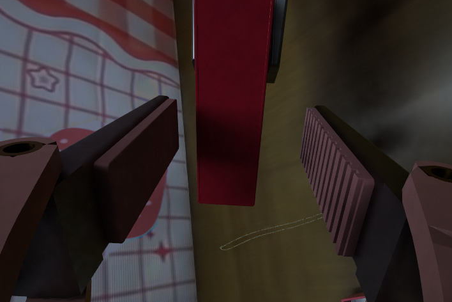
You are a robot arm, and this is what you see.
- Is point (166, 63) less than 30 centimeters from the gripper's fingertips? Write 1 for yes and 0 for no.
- 0
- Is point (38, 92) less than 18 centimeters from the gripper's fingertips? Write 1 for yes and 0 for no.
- 0
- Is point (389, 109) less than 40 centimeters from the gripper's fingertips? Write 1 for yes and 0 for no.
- 1
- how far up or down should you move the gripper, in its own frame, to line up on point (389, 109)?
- down 2.4 centimeters
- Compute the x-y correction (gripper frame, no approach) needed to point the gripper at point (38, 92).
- left 21.4 centimeters, down 2.5 centimeters
